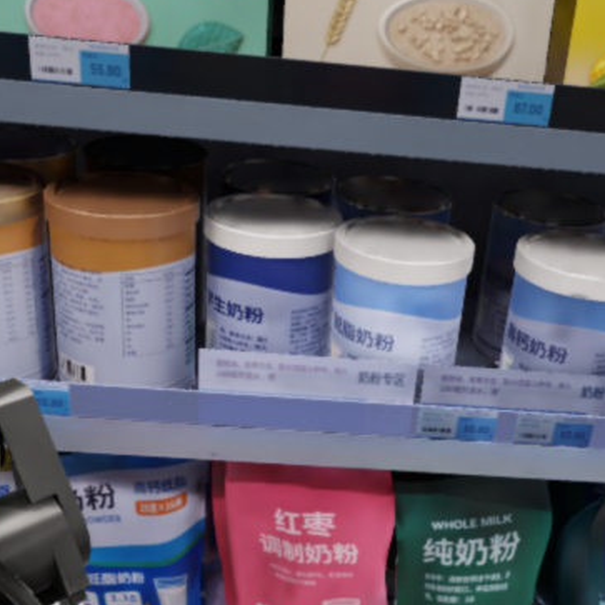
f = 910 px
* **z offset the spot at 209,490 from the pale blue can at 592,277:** 32.4 cm
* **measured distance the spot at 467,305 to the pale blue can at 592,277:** 36.4 cm
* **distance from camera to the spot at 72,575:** 54.8 cm
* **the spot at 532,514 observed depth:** 95.8 cm
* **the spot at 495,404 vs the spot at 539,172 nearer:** the spot at 495,404
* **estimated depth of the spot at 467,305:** 114.7 cm
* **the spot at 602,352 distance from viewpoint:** 81.9 cm
